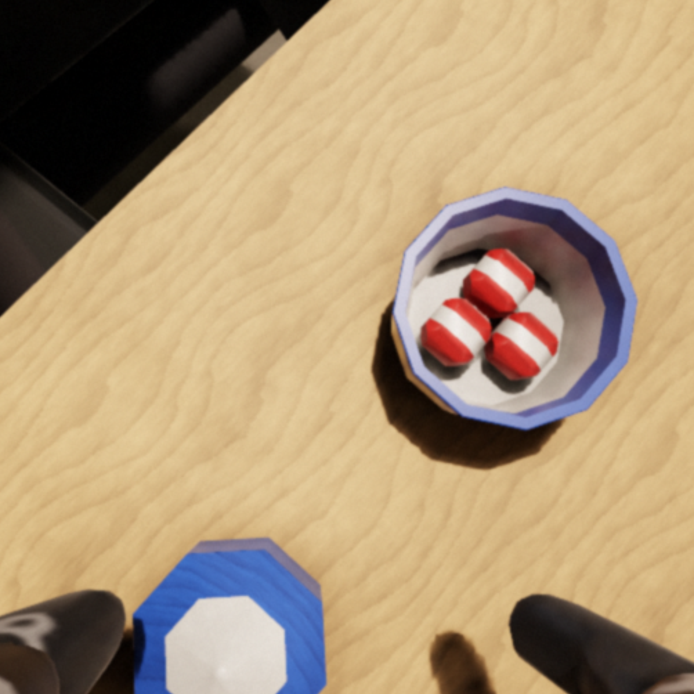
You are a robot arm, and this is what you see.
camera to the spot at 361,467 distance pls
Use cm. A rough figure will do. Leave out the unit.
18
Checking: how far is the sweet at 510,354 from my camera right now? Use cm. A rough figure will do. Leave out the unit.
17
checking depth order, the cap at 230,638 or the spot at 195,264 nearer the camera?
cap at 230,638
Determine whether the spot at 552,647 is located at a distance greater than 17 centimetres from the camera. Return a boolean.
false
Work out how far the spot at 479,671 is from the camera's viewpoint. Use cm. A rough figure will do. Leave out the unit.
18
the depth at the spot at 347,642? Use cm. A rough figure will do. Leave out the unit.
18
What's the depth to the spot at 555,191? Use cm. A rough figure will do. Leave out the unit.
19
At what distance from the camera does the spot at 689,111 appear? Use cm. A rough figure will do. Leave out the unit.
20
